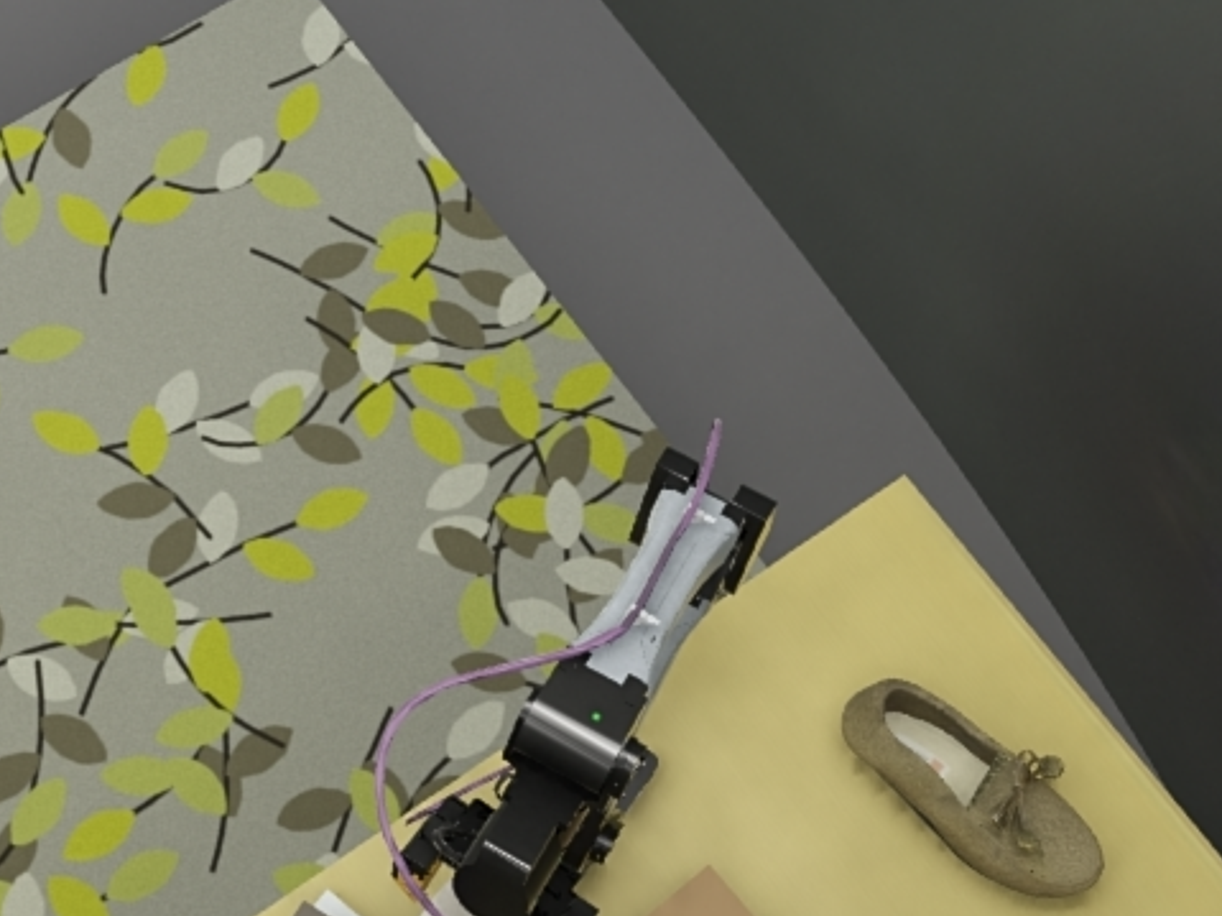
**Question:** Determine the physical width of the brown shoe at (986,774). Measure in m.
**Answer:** Around 0.09 metres across.

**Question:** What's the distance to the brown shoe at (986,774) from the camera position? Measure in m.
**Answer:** 2.14 metres or so.

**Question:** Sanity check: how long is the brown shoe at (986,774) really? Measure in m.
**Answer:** I'd say 0.24 metres.

